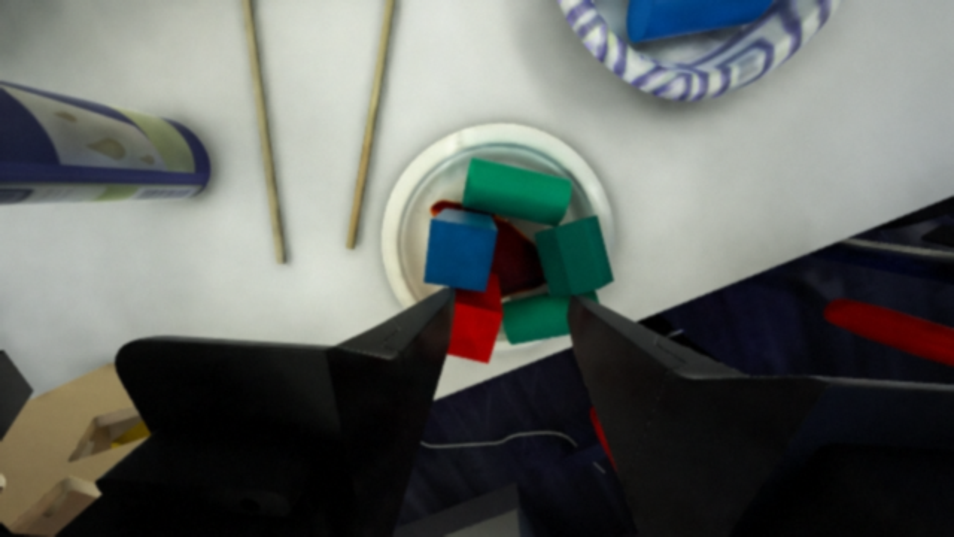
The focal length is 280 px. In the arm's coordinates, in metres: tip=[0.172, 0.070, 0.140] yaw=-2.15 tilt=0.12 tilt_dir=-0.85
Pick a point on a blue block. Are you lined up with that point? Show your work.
Blue block: at (461, 248)
Going straight down, the gripper lands at: (498, 255)
Gap right in the image ≈ -0.022 m
Gap up in the image ≈ 0.017 m
Image right, in the arm's axes = (cos(yaw), sin(yaw)) = (cos(-2.15), sin(-2.15)) = (-0.547, -0.837)
Image up, in the arm's axes = (-sin(yaw), cos(yaw)) = (0.837, -0.547)
Move = gap right × image right + gap up × image up = -0.022 × (-0.547, -0.837) + 0.017 × (0.837, -0.547) = (0.026, 0.009) m
New position = tip + move = (0.172, 0.070) + (0.026, 0.009) = (0.198, 0.079) m
Distance to move = √(0.026² + 0.009²) = 0.028 m
Lined up (within 0.02 m)? 0.028 ≥ 0.02, so no
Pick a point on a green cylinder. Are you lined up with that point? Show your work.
Green cylinder: at (537, 194)
Going straight down, the gripper lands at: (498, 255)
Gap right in the image ≈ 0.018 m
Gap up in the image ≈ 0.040 m
Image right, in the arm's axes = (cos(yaw), sin(yaw)) = (cos(-2.15), sin(-2.15)) = (-0.547, -0.837)
Image up, in the arm's axes = (-sin(yaw), cos(yaw)) = (0.837, -0.547)
Move = gap right × image right + gap up × image up = 0.018 × (-0.547, -0.837) + 0.040 × (0.837, -0.547) = (0.024, -0.037) m
New position = tip + move = (0.172, 0.070) + (0.024, -0.037) = (0.196, 0.033) m
Distance to move = √(0.024² + (-0.037)²) = 0.044 m
Lined up (within 0.02 m)? 0.044 ≥ 0.02, so no
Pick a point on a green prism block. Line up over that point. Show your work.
Green prism block: at (585, 251)
Going straight down, the gripper lands at: (498, 255)
Gap right in the image ≈ 0.045 m
Gap up in the image ≈ 0.012 m
Image right, in the arm's axes = (cos(yaw), sin(yaw)) = (cos(-2.15), sin(-2.15)) = (-0.547, -0.837)
Image up, in the arm's axes = (-sin(yaw), cos(yaw)) = (0.837, -0.547)
Move = gap right × image right + gap up × image up = 0.045 × (-0.547, -0.837) + 0.012 × (0.837, -0.547) = (-0.015, -0.044) m
New position = tip + move = (0.172, 0.070) + (-0.015, -0.044) = (0.157, 0.026) m
Distance to move = √((-0.015)² + (-0.044)²) = 0.046 m
Lined up before the move (within 0.02 m)? 0.046 ≥ 0.02, so no
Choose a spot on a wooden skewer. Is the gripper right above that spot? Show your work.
Wooden skewer: at (254, 54)
Going straight down, the gripper lands at: (498, 255)
Gap right in the image ≈ -0.152 m
Gap up in the image ≈ 0.114 m
Image right, in the arm's axes = (cos(yaw), sin(yaw)) = (cos(-2.15), sin(-2.15)) = (-0.547, -0.837)
Image up, in the arm's axes = (-sin(yaw), cos(yaw)) = (0.837, -0.547)
Move = gap right × image right + gap up × image up = -0.152 × (-0.547, -0.837) + 0.114 × (0.837, -0.547) = (0.179, 0.065) m
New position = tip + move = (0.172, 0.070) + (0.179, 0.065) = (0.351, 0.135) m
Distance to move = √(0.179² + 0.065²) = 0.190 m
Lined up (within 0.02 m)? 0.190 ≥ 0.02, so no
